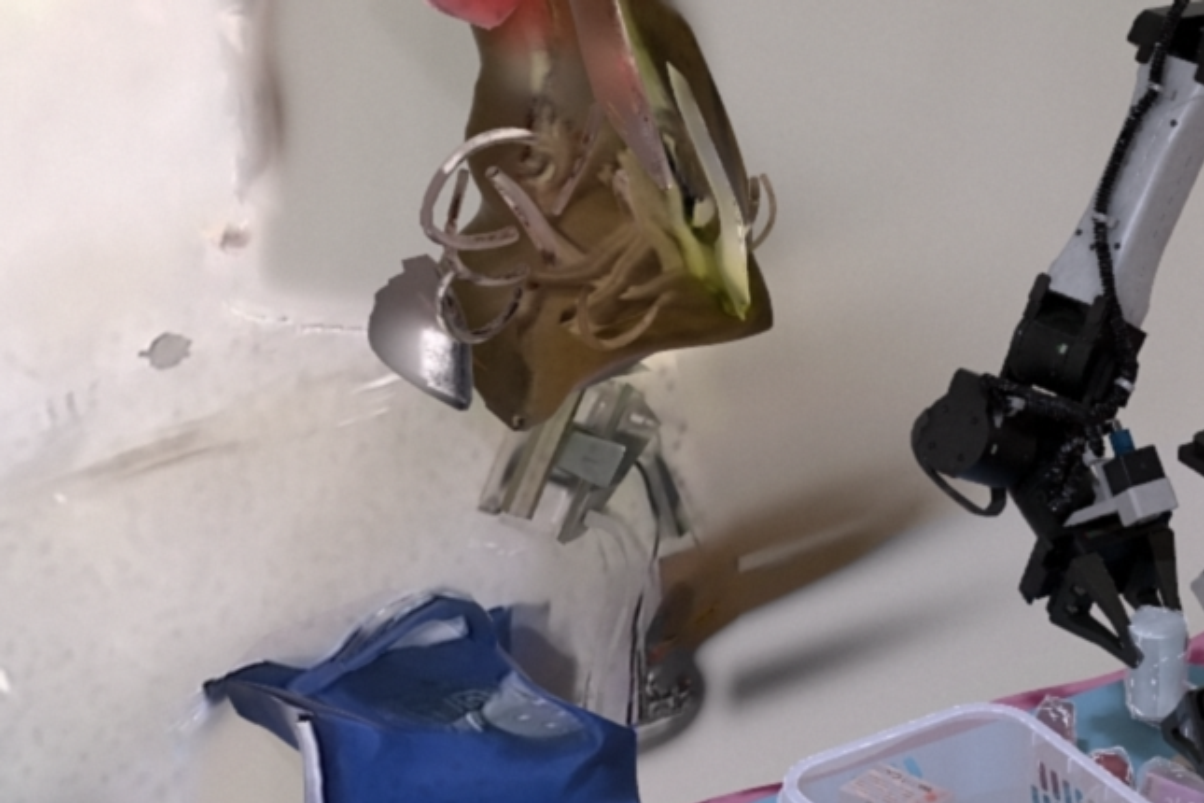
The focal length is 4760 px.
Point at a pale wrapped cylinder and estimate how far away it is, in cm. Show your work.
Location: (1167, 673)
Edge pixels: (1151, 718), (1162, 607)
Apparent size = √((1162 − 1151)² + (718 − 607)²) = 112 px
Physical size ≈ 7.6 cm
Depth = focal length × physical size ÷ apparent size = 4760 × 7.6 ÷ 112 = 323.0 cm
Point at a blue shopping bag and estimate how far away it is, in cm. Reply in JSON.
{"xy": [419, 740], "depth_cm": 355.9}
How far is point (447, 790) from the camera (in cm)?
356.2
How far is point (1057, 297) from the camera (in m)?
3.29
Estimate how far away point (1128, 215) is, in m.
3.25
